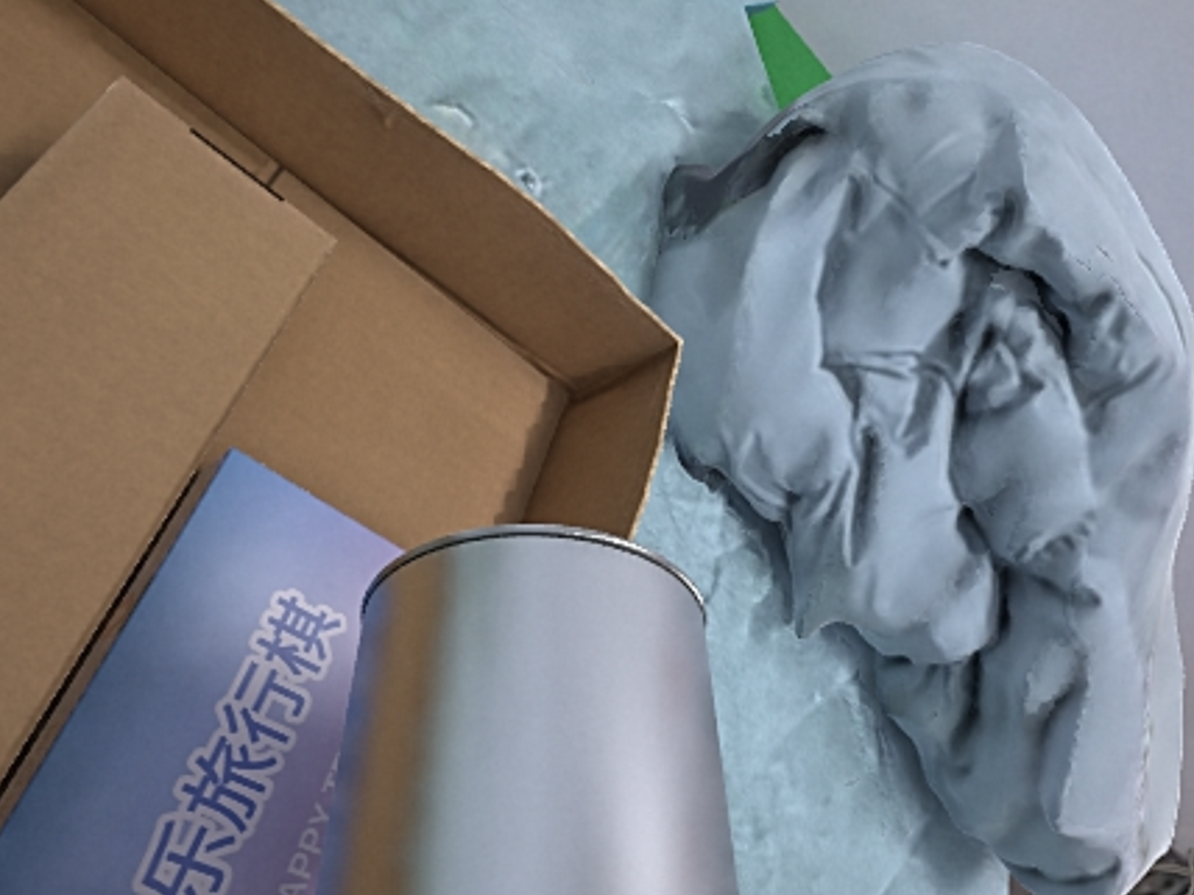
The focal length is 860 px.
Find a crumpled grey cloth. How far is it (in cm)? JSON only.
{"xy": [860, 324], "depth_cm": 45.3}
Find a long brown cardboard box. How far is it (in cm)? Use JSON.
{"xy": [26, 366], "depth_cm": 21.9}
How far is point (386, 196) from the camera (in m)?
0.349
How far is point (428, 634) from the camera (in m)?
0.168
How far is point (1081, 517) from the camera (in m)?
0.470
